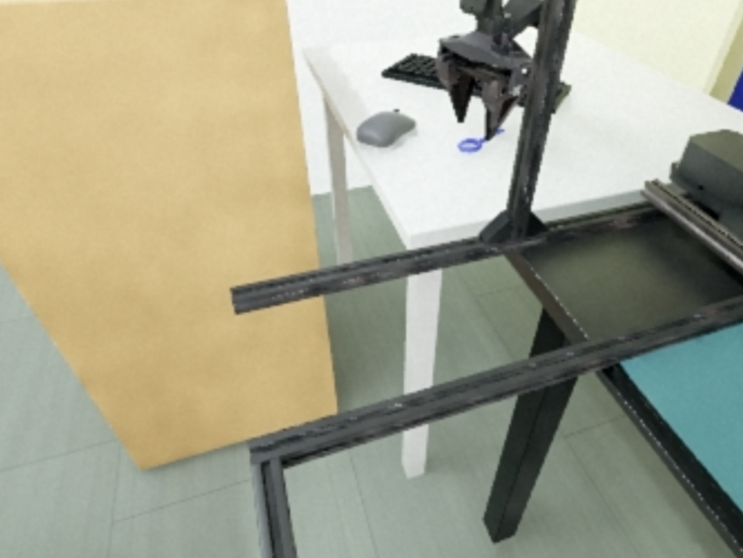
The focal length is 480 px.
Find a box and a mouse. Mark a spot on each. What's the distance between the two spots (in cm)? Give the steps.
Box: pixel (181, 70), depth ≈ 62.3 cm
Mouse: pixel (391, 126), depth ≈ 74.8 cm
Offset across the image ≈ 26.8 cm
Depth offset = 74.8 − 62.3 = 12.5 cm
Distance = √(offset across the image² + depth offset²) = √(26.8² + 12.5²) = 29.6 cm
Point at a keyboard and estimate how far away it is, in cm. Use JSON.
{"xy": [404, 68], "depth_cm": 98.2}
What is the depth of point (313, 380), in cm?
109.6
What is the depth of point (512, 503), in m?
0.868
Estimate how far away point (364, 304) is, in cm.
150.1
